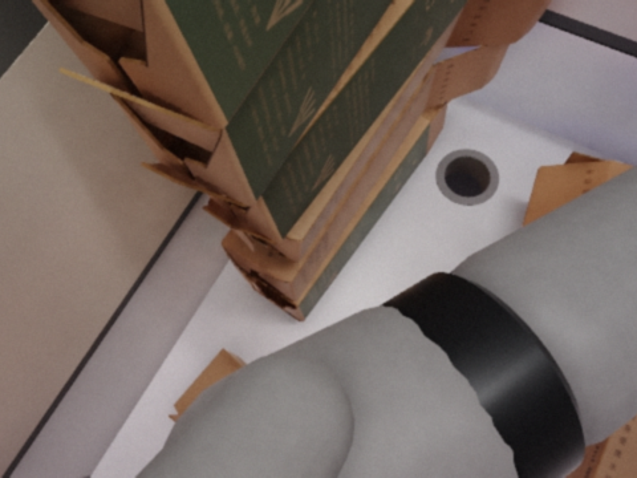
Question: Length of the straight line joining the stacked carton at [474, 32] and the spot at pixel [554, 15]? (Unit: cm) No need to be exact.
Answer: 7cm

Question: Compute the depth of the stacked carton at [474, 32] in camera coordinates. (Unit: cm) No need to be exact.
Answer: 40cm

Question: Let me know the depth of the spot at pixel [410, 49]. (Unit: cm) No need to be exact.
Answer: 31cm

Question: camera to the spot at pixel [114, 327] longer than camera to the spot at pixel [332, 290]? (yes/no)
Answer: No

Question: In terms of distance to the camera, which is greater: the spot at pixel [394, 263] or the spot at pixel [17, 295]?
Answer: The spot at pixel [394, 263]

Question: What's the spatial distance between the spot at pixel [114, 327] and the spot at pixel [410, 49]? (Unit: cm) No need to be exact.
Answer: 27cm

